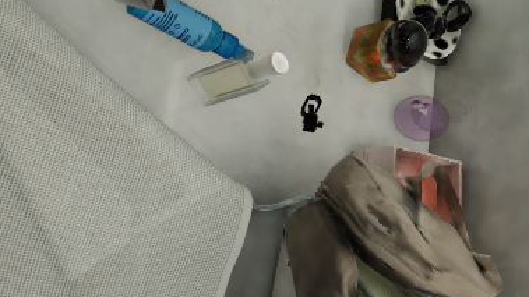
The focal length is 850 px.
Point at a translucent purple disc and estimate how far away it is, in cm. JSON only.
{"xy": [422, 117], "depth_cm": 88.0}
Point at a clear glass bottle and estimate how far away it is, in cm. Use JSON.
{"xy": [235, 70], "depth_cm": 70.2}
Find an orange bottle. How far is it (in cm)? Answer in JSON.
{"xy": [360, 49], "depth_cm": 86.6}
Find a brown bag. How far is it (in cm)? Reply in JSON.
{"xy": [335, 227], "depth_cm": 68.5}
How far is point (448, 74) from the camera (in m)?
0.940
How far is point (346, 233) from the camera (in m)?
0.682
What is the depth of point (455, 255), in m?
0.717
